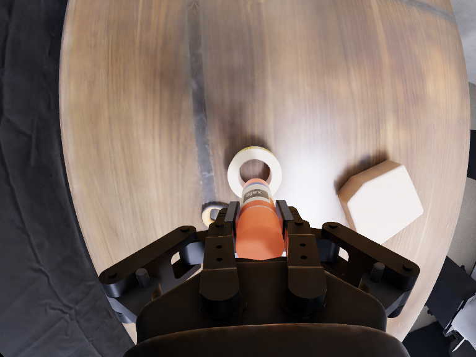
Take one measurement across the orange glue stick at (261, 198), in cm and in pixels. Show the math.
True size ~ 2.4 cm
Edges: (241, 199), (272, 198)
Size in the image = sqrt((272 - 241)**2 + (199 - 198)**2) = 31 px
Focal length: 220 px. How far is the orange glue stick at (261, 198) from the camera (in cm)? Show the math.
Depth = focal length * true size / size in the image = 220 * 2.4 / 31 = 17.0 cm
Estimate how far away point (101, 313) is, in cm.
41.7
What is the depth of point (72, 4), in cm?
22.1
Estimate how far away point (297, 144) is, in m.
0.263
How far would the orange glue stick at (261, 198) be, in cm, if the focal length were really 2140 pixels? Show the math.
Depth = focal length * true size / size in the image = 2140 * 2.4 / 31 = 165.7 cm
